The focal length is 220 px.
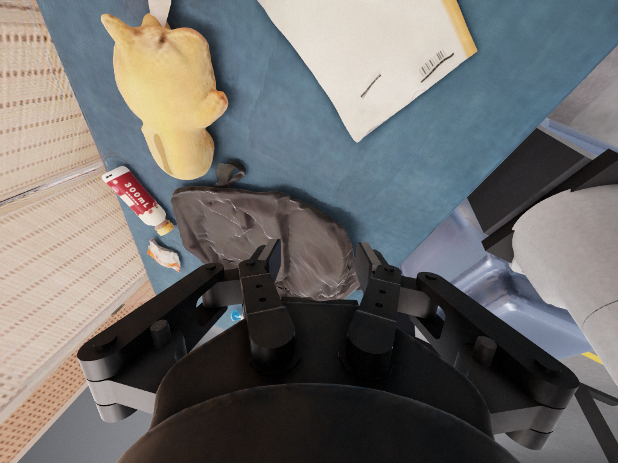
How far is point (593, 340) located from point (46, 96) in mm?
943

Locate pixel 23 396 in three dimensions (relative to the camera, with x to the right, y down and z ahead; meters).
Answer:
(-0.789, 0.457, 0.610)

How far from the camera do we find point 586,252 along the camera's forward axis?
0.759 feet

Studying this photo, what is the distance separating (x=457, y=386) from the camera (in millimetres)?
56

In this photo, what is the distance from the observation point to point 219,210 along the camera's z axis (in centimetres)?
46.7

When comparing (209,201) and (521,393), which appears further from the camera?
(209,201)

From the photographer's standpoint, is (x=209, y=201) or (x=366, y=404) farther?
(x=209, y=201)

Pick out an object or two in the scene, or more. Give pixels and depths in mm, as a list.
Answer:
- yellow plush toy (178,70): 262 mm

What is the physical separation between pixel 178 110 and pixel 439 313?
0.67m

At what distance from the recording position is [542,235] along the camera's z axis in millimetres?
277

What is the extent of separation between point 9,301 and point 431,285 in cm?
95.6

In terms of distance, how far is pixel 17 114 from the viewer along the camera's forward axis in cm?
44.2

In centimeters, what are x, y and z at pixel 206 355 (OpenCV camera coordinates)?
(-2.9, 3.5, 6.2)

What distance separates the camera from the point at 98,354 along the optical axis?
6.0 centimetres

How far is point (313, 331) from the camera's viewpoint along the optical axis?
72mm

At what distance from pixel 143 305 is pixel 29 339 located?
93.2cm

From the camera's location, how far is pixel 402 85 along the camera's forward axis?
265 mm

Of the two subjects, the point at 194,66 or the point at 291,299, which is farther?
the point at 194,66
